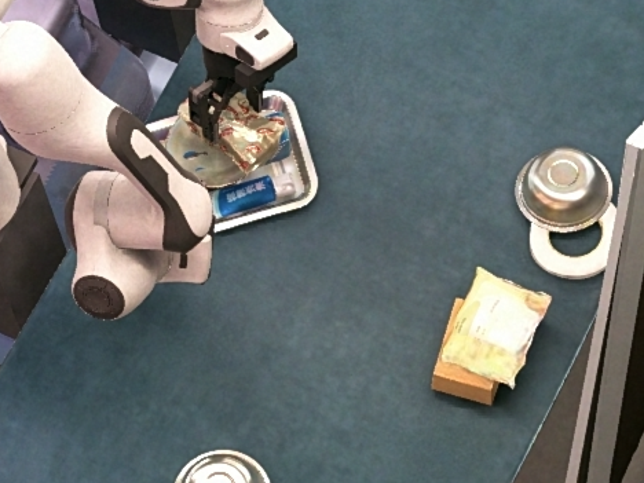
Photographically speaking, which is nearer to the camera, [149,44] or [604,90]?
[604,90]

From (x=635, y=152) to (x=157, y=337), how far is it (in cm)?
119.7

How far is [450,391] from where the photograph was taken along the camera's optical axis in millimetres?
3939

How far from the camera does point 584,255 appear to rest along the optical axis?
4.016 meters

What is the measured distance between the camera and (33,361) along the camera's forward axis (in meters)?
4.003

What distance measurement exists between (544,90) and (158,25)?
0.645 meters

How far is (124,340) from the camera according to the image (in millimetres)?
4007

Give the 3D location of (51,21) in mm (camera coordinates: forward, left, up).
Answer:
(4170, 377, 307)

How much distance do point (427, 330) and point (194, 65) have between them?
0.514 metres

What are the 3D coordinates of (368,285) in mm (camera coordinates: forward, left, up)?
(4017, -62, -59)

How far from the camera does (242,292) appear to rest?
4.024m

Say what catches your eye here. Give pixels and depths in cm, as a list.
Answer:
- white ring (595,259): 399.9 cm
- brown cardboard box (485,391): 389.7 cm
- yellow snack bag (476,333): 390.0 cm

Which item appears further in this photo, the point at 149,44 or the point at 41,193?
the point at 149,44

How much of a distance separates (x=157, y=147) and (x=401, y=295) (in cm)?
52.5

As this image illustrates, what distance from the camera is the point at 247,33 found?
12.560 ft

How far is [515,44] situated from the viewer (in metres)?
4.144

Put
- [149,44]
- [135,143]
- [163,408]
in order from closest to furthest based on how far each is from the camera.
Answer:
[135,143]
[163,408]
[149,44]

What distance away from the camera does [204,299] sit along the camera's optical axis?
13.199ft
